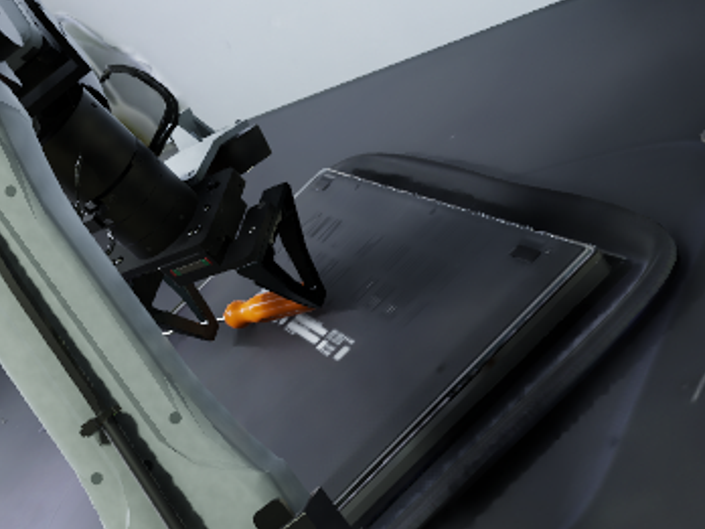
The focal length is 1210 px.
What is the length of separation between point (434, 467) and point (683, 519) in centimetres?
14.6

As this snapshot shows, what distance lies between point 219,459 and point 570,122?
0.522m

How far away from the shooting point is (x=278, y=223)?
2.515 ft

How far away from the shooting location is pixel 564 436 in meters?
0.615

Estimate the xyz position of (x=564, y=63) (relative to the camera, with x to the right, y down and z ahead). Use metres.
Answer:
(0.159, -0.152, 0.934)

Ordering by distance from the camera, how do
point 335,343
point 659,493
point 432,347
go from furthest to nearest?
point 335,343, point 432,347, point 659,493

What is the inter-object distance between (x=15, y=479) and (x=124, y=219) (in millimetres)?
338

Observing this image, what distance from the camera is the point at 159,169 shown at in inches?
28.99

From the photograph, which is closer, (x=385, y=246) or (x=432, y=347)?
(x=432, y=347)

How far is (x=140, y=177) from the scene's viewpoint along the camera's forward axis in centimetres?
72.3

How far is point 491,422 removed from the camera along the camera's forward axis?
2.113ft

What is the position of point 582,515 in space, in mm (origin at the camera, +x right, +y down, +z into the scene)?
(102, 112, 568)

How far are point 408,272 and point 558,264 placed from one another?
117 millimetres

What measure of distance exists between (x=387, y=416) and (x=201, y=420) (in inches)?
10.58

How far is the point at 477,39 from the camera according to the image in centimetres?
107.8

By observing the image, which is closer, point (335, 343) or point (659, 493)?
point (659, 493)

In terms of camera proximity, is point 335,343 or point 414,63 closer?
point 335,343

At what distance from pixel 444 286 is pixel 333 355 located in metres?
0.081

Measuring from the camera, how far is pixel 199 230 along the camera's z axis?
729 mm

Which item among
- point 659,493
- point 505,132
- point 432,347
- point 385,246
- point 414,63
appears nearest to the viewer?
point 659,493

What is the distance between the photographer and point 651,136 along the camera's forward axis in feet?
2.557

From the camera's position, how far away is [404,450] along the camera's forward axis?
0.647 metres

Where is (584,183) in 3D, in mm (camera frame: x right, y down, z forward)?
(145, -52, 785)
